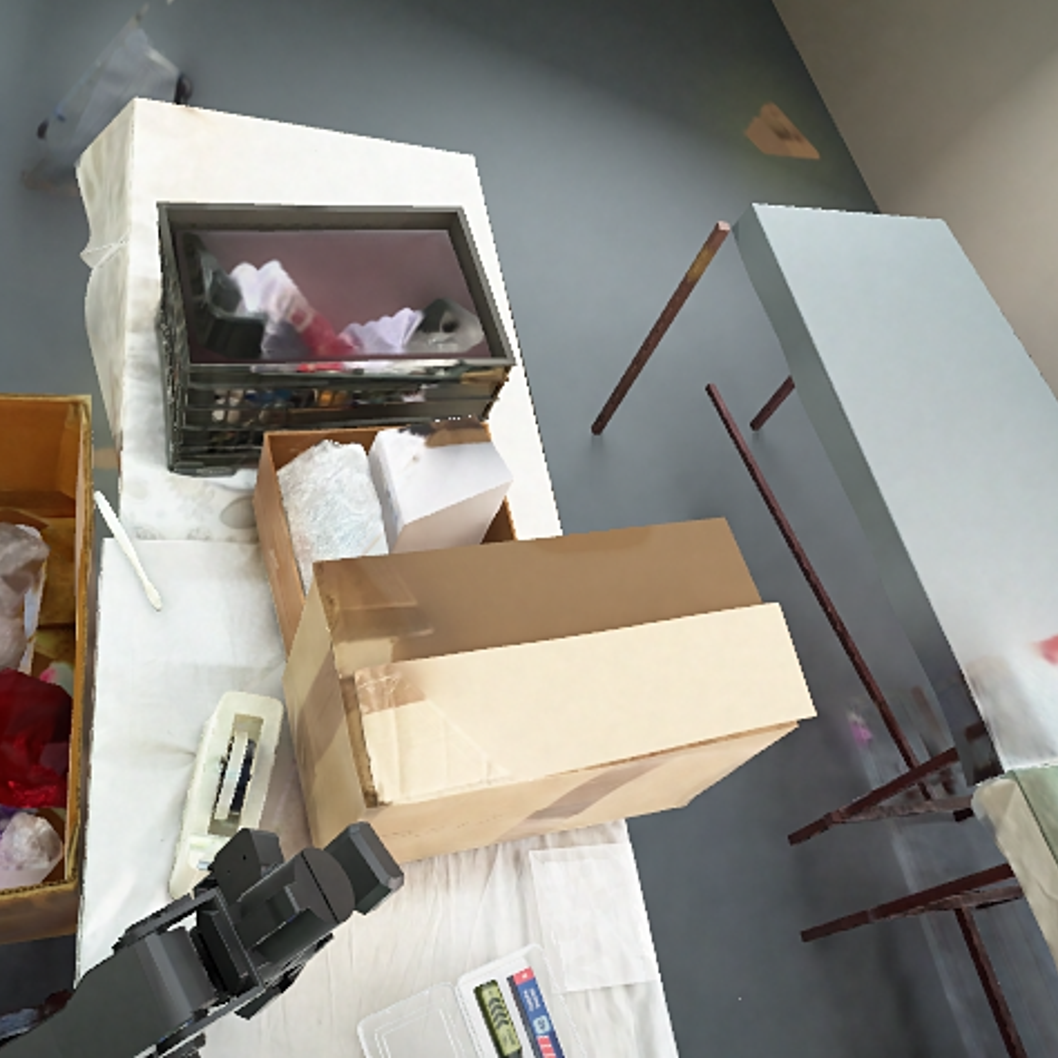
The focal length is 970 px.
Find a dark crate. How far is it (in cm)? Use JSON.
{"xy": [318, 393], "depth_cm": 124.0}
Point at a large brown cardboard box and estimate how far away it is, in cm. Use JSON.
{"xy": [657, 657], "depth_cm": 96.0}
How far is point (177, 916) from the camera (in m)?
0.65
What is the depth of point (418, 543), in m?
1.17
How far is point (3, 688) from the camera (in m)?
1.27
